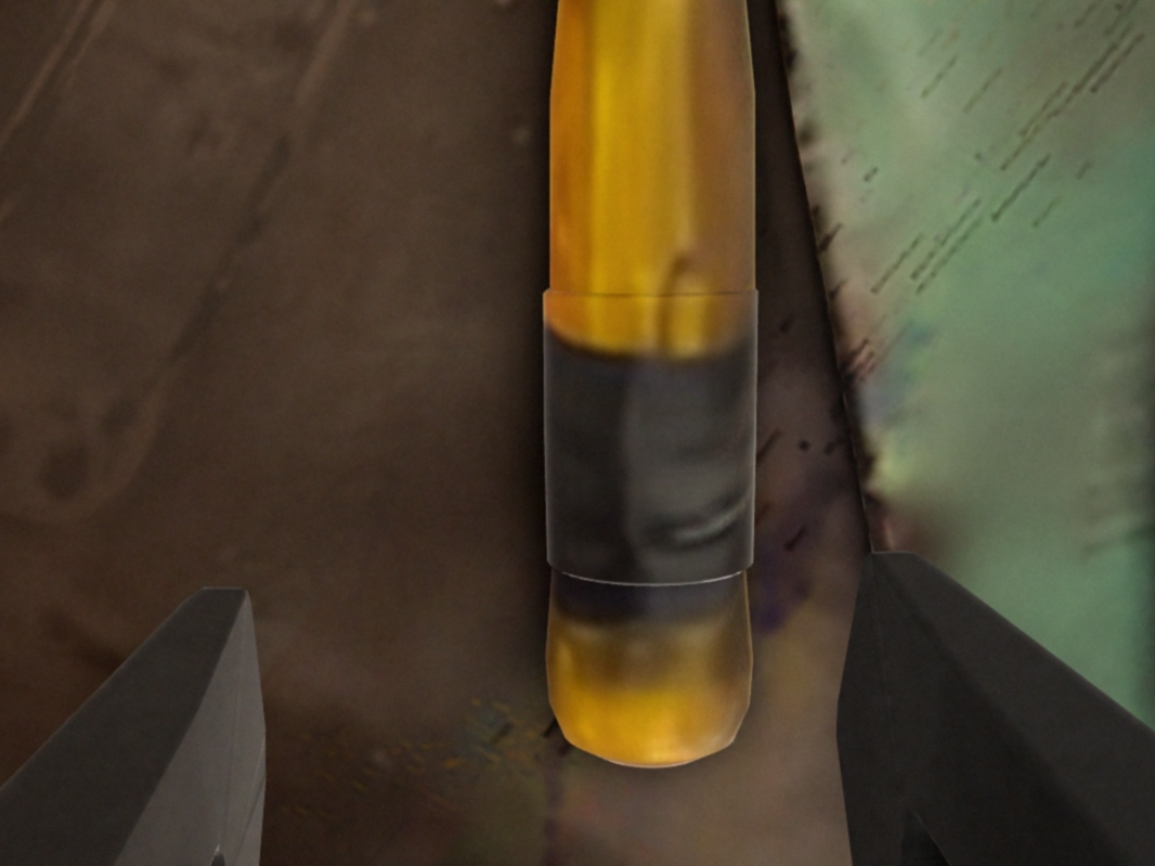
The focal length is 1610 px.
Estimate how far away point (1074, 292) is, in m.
0.140
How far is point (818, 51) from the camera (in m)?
0.139
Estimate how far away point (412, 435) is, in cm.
14.7
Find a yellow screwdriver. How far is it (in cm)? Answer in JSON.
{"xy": [630, 228], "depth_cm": 12.7}
